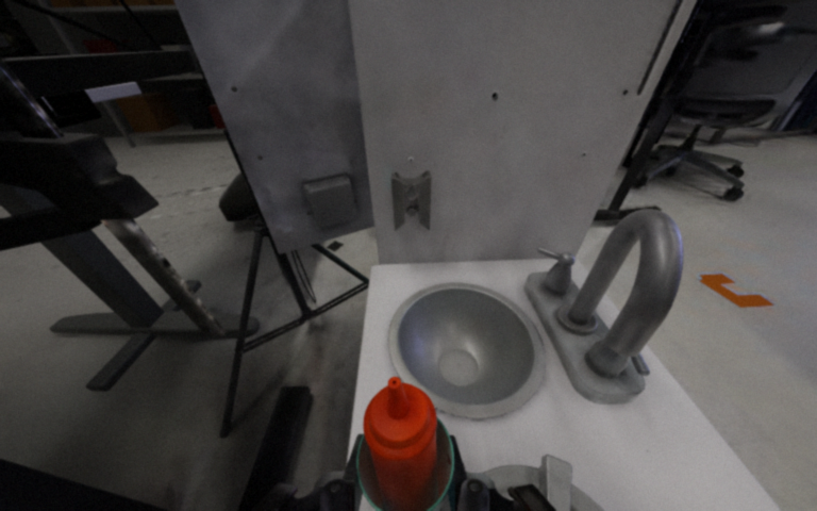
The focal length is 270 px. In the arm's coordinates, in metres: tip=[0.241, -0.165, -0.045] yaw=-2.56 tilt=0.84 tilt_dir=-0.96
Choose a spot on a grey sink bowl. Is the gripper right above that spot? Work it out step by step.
Grey sink bowl: at (439, 348)
Spot straight below the gripper: (408, 467)
Offset right in the picture ≈ 0.038 m
Offset up in the picture ≈ 0.145 m
Picture right, in the arm's axes = (cos(yaw), sin(yaw)) = (cos(-2.56), sin(-2.56)) = (-0.836, -0.549)
Picture up, in the arm's axes = (-sin(yaw), cos(yaw)) = (0.549, -0.836)
Move = offset right × picture right + offset up × picture up = 0.038 × (-0.836, -0.549) + 0.145 × (0.549, -0.836) = (0.048, -0.142) m
Target = tip + move = (0.241, -0.165) + (0.048, -0.142) = (0.289, -0.307) m
Distance to move = √(0.048² + (-0.142)²) = 0.150 m
Lined up (within 0.02 m)? 0.150 ≥ 0.02, so no
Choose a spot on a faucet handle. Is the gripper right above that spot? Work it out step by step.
Faucet handle: at (565, 260)
Spot straight below the gripper: (408, 467)
Offset right in the picture ≈ 0.173 m
Offset up in the picture ≈ 0.176 m
Picture right, in the arm's axes = (cos(yaw), sin(yaw)) = (cos(-2.56), sin(-2.56)) = (-0.836, -0.549)
Picture up, in the arm's axes = (-sin(yaw), cos(yaw)) = (0.549, -0.836)
Move = offset right × picture right + offset up × picture up = 0.173 × (-0.836, -0.549) + 0.176 × (0.549, -0.836) = (-0.048, -0.242) m
Target = tip + move = (0.241, -0.165) + (-0.048, -0.242) = (0.193, -0.407) m
Distance to move = √((-0.048)² + (-0.242)²) = 0.247 m
Lined up (within 0.02 m)? 0.247 ≥ 0.02, so no
